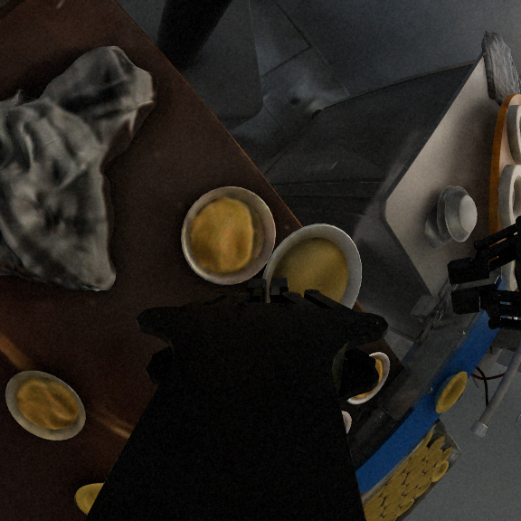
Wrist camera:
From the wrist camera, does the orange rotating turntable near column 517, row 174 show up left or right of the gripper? right
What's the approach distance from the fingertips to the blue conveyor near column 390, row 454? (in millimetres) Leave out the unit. 125
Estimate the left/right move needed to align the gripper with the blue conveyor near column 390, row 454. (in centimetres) 16.8 right
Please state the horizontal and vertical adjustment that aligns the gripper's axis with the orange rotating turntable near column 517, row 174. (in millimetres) 362 right, then 102 up
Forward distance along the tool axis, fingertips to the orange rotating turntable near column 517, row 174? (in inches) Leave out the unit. 8.0
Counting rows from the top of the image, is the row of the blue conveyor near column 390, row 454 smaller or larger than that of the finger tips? larger
